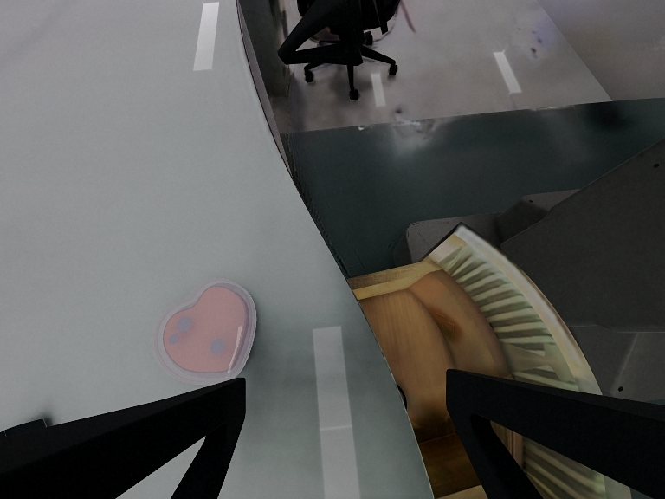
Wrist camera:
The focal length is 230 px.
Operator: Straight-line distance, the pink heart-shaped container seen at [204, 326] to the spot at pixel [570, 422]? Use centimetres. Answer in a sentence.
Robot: Measured in 3D, the distance from the pink heart-shaped container seen at [204, 326] to the spot at pixel [570, 422] is 13.6cm.
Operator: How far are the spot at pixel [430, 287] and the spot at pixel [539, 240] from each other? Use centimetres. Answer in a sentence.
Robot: The distance from the spot at pixel [430, 287] to the spot at pixel [539, 240] is 22.7cm.
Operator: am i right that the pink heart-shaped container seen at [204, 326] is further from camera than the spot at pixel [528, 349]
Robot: Nope
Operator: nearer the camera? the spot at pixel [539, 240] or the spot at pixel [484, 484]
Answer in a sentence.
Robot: Of the spot at pixel [539, 240] and the spot at pixel [484, 484], the camera is closer to the spot at pixel [484, 484].
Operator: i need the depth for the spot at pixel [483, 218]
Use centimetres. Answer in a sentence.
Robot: The image puts the spot at pixel [483, 218] at a depth of 72.1cm.
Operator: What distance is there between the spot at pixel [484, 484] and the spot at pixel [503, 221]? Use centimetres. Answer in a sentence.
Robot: A straight line from the spot at pixel [484, 484] to the spot at pixel [503, 221] would be 77.8cm long.
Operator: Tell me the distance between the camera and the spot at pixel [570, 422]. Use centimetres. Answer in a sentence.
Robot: Relative to the camera, the spot at pixel [570, 422] sits at a depth of 4.1cm.
